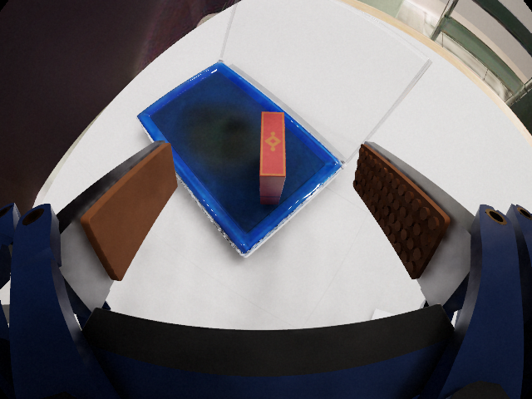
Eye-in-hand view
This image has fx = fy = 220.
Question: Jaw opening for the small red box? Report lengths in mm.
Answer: Roughly 10 mm.

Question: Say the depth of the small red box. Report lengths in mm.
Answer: Roughly 88 mm.

